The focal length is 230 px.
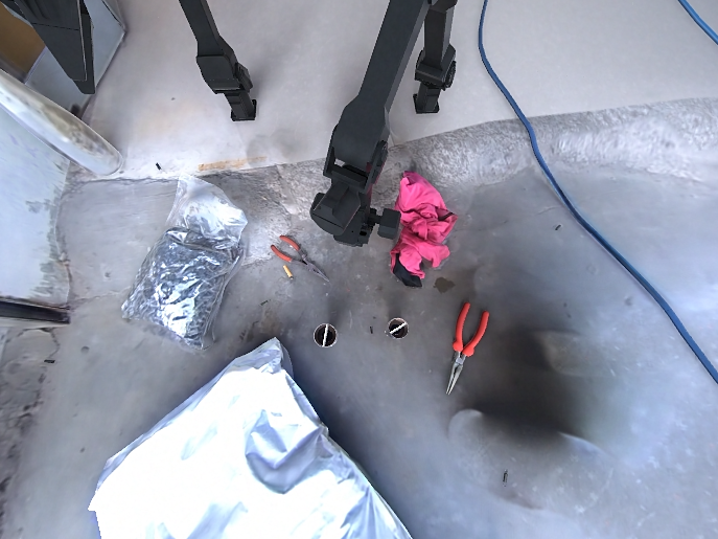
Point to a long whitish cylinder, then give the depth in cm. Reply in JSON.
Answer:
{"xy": [50, 126], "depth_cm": 45.3}

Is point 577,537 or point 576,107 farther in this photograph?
point 576,107

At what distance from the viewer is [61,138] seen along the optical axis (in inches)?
18.58

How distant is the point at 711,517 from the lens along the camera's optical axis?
17.20 inches

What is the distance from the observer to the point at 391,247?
1.924 ft

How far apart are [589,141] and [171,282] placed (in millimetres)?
1090

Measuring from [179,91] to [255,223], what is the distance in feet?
1.611

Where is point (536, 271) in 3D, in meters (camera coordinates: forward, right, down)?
(0.574, 0.429, 0.006)

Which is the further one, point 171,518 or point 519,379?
point 519,379

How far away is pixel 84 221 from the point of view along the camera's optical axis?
0.529 m

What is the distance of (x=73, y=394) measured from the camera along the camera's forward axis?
1.535ft

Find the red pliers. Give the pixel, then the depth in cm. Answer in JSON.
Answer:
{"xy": [467, 352], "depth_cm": 50.1}

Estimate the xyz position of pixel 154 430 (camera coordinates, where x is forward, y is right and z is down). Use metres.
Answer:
(0.380, -0.340, 0.267)

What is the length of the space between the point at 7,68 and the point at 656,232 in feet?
5.096

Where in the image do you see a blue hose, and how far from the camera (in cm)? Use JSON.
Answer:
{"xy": [678, 324], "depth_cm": 53.3}

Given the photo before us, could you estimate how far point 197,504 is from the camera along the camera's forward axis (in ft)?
1.098

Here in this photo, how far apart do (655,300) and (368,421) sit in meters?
0.715

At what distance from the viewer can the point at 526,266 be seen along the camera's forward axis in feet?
1.897

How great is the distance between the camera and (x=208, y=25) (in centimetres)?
45.6

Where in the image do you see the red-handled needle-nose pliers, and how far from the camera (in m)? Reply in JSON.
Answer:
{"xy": [304, 259], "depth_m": 0.564}

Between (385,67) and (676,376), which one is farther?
(676,376)

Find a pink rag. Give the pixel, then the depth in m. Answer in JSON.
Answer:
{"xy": [419, 217], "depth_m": 0.550}
